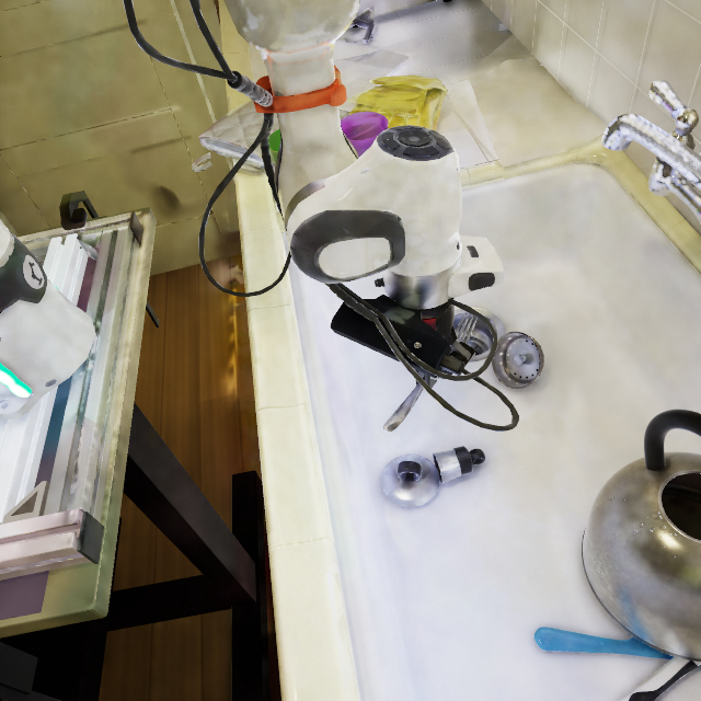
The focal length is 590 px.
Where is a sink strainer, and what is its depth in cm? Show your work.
Location: (513, 362)
Opposite edges: (518, 332), (518, 388)
Size in the image = 388 - 332 = 56 px
Physical size: about 7.9 cm
Depth = focal length * physical size / size in the image = 590 * 7.9 / 56 = 83.2 cm
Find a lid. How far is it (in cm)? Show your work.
Location: (412, 477)
Opposite edges: (381, 480), (440, 480)
Size in the image = 440 - 381 = 59 px
Physical size: about 7.5 cm
Depth = focal length * physical size / size in the image = 590 * 7.5 / 59 = 75.0 cm
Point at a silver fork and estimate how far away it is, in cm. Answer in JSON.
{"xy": [409, 403], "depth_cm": 77.6}
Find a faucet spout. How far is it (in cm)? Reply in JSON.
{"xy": [631, 125], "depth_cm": 56.4}
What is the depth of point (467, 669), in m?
0.608
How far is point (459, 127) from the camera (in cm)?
94.6
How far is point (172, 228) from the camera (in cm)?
214.4
